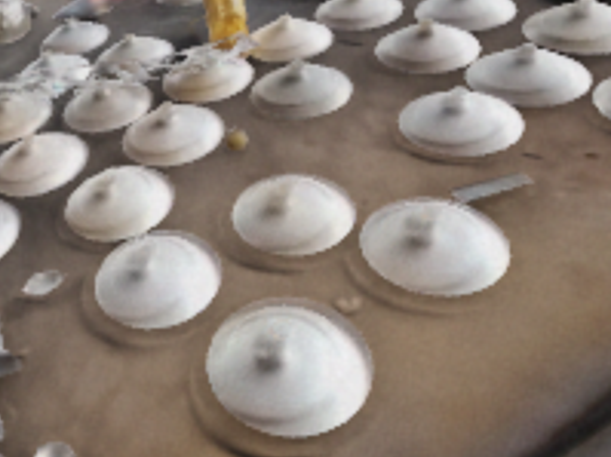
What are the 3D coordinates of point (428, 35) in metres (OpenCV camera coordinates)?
(0.032, -0.058, 0.197)

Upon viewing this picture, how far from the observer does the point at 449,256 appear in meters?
0.136

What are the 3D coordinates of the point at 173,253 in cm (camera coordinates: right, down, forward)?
(-2.9, 0.5, 13.6)

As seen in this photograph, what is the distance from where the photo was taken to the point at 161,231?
0.148 m

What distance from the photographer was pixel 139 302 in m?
0.130

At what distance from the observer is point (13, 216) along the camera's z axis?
153 millimetres

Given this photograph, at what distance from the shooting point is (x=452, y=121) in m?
0.168

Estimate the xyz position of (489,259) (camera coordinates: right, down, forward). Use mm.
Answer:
(31, 4, 139)

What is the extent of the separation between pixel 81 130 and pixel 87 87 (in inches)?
0.52

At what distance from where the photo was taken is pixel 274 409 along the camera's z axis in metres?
0.115

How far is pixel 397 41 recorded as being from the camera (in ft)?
0.660

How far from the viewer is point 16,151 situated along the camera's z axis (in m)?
0.165

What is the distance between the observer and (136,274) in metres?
0.132
